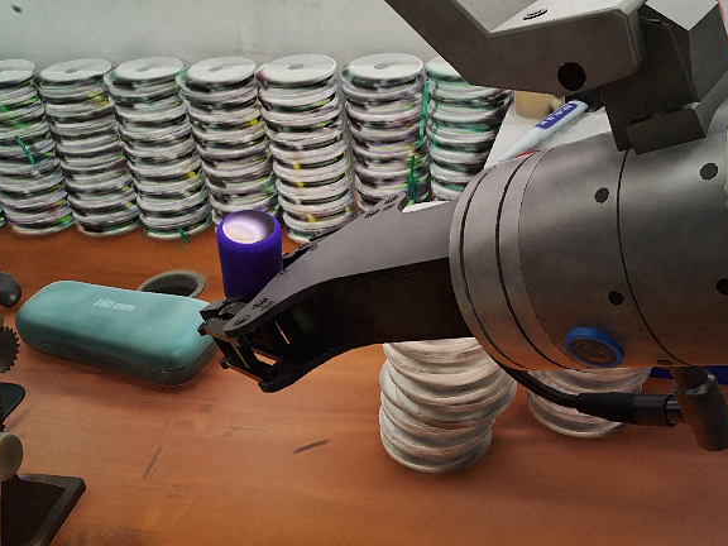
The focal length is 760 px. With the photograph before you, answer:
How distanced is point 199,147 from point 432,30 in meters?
0.537

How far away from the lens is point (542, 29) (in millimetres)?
149

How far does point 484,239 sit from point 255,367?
0.108 m

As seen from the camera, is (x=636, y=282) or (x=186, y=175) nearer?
(x=636, y=282)

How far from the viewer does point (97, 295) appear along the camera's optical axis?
1.870 feet

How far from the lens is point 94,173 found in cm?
70.4

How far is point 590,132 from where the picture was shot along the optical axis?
0.540 metres

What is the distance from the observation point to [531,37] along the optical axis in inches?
5.95

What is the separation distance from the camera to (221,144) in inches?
25.53

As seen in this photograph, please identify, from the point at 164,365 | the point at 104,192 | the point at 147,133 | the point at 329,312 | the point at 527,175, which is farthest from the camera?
the point at 104,192

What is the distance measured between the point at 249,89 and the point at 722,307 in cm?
54.9

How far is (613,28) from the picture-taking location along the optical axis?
139mm

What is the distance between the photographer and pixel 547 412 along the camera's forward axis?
0.464 m

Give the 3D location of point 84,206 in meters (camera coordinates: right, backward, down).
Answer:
(-0.261, -0.717, -0.062)

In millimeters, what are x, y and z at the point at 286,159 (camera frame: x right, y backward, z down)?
(-65, -641, -95)

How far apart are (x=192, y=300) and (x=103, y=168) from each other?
22.4cm

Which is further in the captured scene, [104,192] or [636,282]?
[104,192]

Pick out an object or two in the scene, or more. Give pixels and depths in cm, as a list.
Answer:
- teal glasses case (152, 339): 51.9 cm
